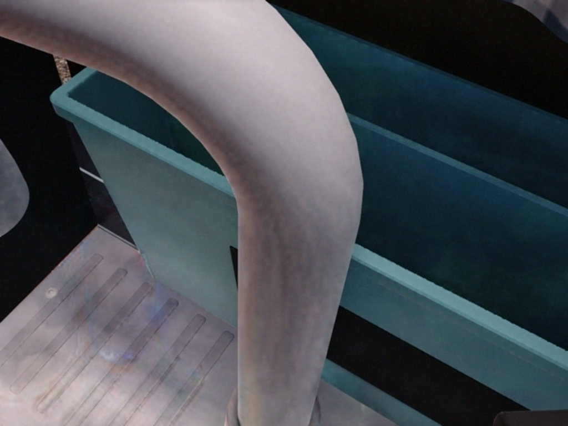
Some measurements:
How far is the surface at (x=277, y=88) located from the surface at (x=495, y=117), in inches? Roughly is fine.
5 inches

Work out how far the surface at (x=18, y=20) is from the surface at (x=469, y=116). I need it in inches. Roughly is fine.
6 inches

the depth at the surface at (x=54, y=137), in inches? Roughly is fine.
12 inches

